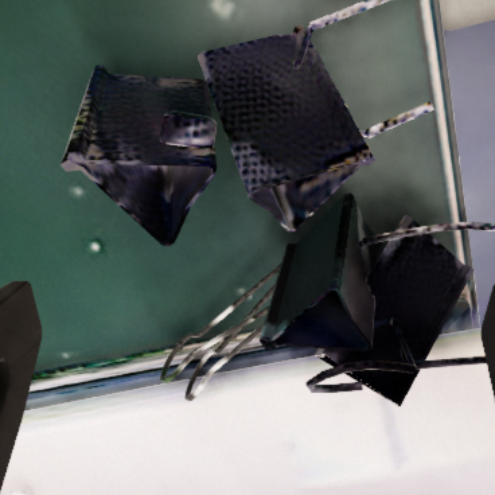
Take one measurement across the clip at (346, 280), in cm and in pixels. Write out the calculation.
Physical size ≈ 6.4 cm
Edge pixels: (344, 391), (349, 192)
Apparent size = √((349 − 344)² + (391 − 192)²) = 199 px
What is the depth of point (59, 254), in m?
0.210
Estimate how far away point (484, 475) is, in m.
0.256
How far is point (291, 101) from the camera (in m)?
0.155
